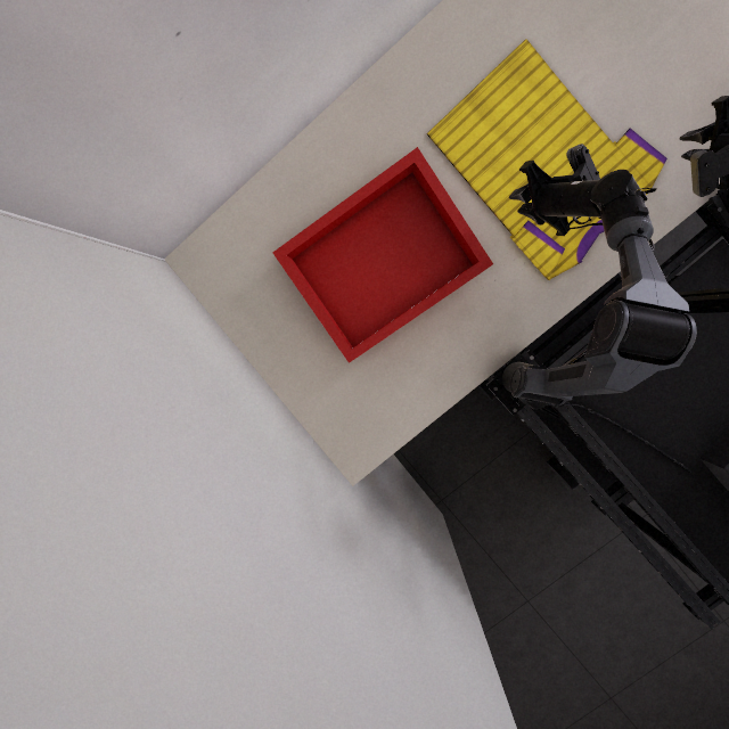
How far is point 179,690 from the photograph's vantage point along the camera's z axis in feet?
1.024

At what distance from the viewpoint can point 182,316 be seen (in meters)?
0.814

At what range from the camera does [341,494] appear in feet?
2.910

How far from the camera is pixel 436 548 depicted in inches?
50.34

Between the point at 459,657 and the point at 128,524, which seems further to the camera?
the point at 459,657

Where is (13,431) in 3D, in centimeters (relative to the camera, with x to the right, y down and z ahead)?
(-29.4, 5.6, 34.1)

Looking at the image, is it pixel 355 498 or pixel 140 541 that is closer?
pixel 140 541

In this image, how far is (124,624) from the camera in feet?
1.020

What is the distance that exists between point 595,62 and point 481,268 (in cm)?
50.3

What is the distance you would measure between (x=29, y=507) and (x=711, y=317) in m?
1.224

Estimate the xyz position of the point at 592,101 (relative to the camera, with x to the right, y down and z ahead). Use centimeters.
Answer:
(49.1, -56.4, 87.5)

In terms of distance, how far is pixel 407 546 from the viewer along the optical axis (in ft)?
3.405

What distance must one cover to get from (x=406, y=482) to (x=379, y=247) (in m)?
0.974

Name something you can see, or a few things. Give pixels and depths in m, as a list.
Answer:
- tub (360, 244): 0.920 m

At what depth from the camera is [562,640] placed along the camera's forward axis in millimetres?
1811

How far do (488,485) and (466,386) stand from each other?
0.968 m

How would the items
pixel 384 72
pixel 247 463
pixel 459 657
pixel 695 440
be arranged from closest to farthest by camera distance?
pixel 247 463, pixel 459 657, pixel 384 72, pixel 695 440

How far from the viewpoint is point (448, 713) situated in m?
0.637
